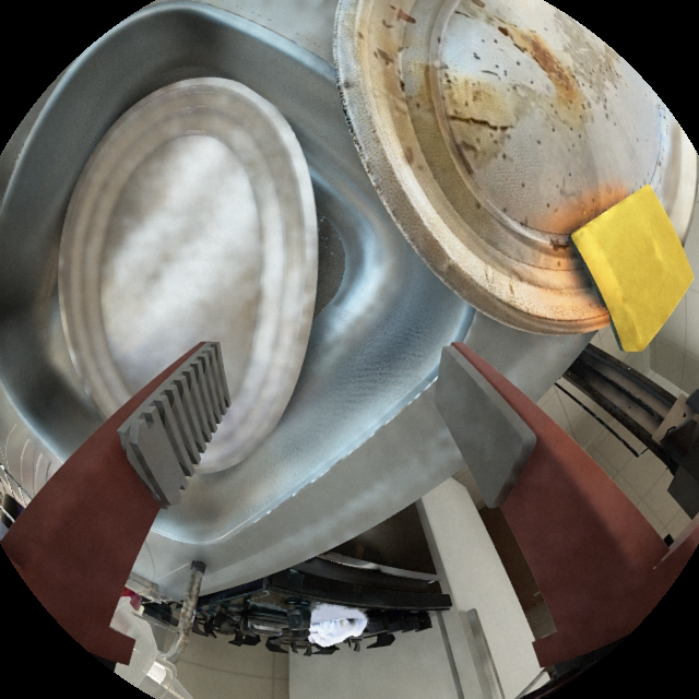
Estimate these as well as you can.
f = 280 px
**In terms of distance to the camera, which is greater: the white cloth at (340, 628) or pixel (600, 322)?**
The white cloth at (340, 628).

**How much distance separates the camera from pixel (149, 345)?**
24.0 centimeters.

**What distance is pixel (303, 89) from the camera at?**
10.9 centimeters.

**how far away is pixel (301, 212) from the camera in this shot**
19.1 centimeters.

